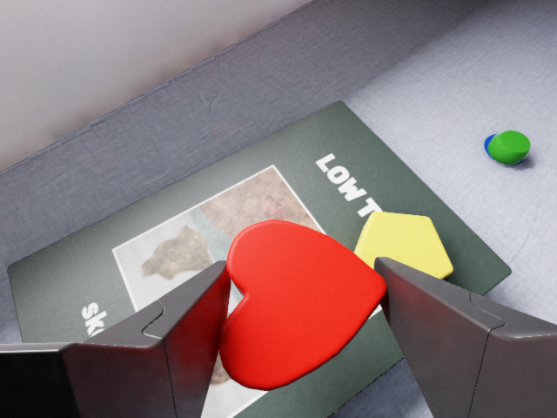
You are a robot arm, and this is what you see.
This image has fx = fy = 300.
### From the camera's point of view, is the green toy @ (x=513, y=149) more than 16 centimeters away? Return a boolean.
true

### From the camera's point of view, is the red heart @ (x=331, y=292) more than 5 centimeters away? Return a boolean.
true

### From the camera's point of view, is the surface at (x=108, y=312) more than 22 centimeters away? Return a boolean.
false

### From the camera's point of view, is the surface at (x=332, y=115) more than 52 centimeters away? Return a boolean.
false

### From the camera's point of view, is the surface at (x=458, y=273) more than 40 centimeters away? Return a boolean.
false

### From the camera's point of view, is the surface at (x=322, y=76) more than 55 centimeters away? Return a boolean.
false

